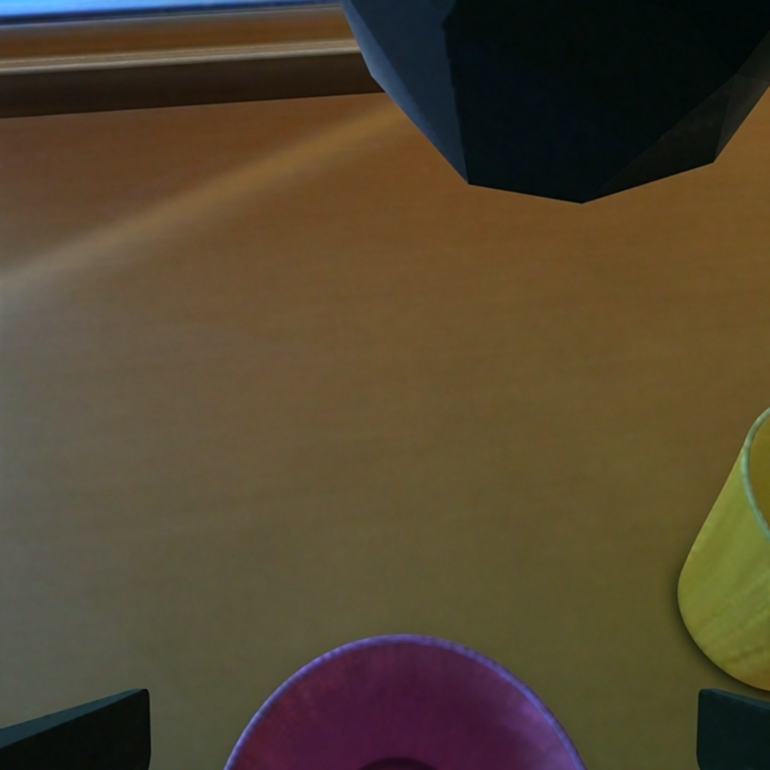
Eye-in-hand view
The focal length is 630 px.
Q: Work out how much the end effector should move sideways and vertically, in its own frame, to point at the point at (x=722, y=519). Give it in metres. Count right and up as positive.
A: +0.091, +0.017
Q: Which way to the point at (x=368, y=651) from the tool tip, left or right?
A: left
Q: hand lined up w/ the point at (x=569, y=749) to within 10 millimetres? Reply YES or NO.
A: NO
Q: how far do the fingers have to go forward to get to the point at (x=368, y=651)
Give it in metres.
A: 0.027
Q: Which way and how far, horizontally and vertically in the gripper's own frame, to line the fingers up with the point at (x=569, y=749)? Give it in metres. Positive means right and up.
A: +0.030, -0.013
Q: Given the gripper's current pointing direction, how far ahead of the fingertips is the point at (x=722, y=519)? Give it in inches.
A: 2.8
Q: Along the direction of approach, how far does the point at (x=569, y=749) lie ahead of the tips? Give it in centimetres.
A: 1.2
